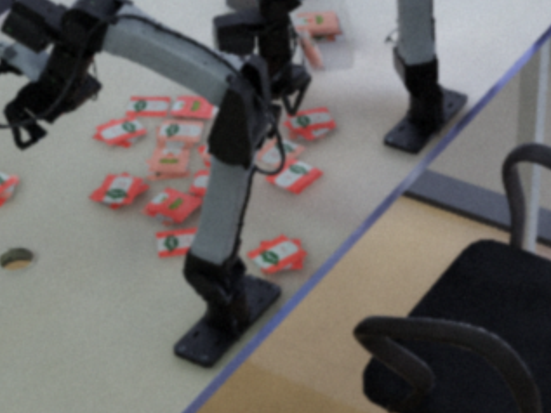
> whats closer to the camera the point at x=21, y=28 or the pink tea packet @ x=160, y=160
Answer in a sentence.
Of the pink tea packet @ x=160, y=160 and the point at x=21, y=28, the one nearer the lens is the point at x=21, y=28.
> Can you estimate how far the pink tea packet @ x=160, y=160 is from the point at x=418, y=125? Answer in a sentence.
The real-world distance between the point at x=418, y=125 and the pink tea packet @ x=160, y=160 is approximately 46cm.
> Say the depth of the point at x=19, y=6. Answer in a sentence.
The photo places the point at x=19, y=6 at a depth of 201cm.
